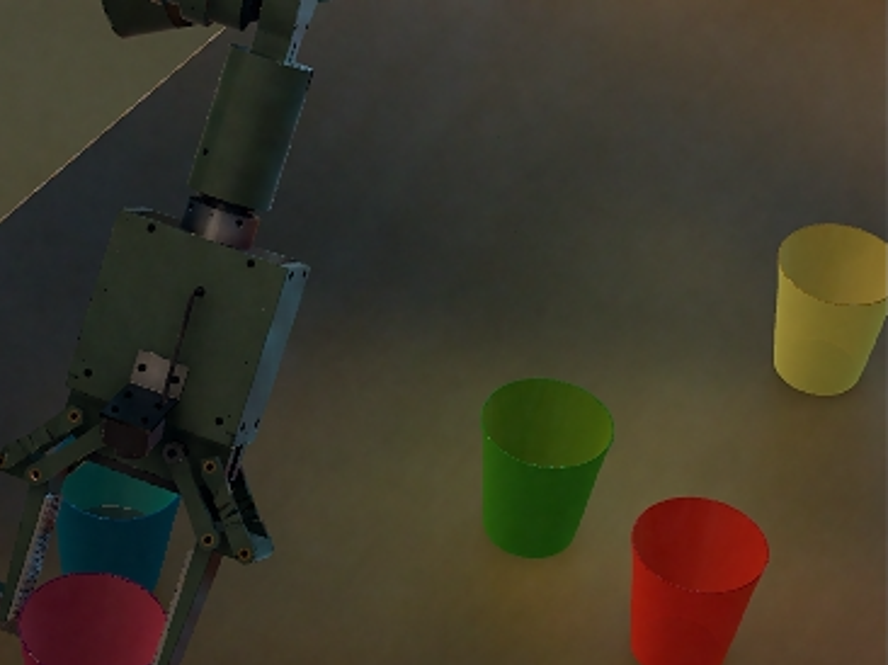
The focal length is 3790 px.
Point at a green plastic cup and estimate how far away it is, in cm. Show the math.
Position in the image: (547, 438)
Edge pixels: (547, 378), (547, 557)
Apparent size = 557 − 378 = 179 px
Physical size ≈ 10.4 cm
Distance = focal length × physical size ÷ apparent size = 3790 × 10.4 ÷ 179 = 220.2 cm
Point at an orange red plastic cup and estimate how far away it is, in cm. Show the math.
Position in the image: (714, 559)
Edge pixels: (630, 589), (754, 589)
Apparent size = 754 − 630 = 124 px
Physical size ≈ 7.0 cm
Distance = focal length × physical size ÷ apparent size = 3790 × 7.0 ÷ 124 = 214.0 cm
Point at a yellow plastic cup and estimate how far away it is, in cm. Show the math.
Position in the image: (838, 263)
Edge pixels: (826, 395), (836, 223)
Apparent size = √((836 − 826)² + (395 − 223)²) = 172 px
Physical size ≈ 10.5 cm
Distance = focal length × physical size ÷ apparent size = 3790 × 10.5 ÷ 172 = 231.4 cm
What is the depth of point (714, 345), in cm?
236.0
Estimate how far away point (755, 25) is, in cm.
261.3
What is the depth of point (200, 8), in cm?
184.0
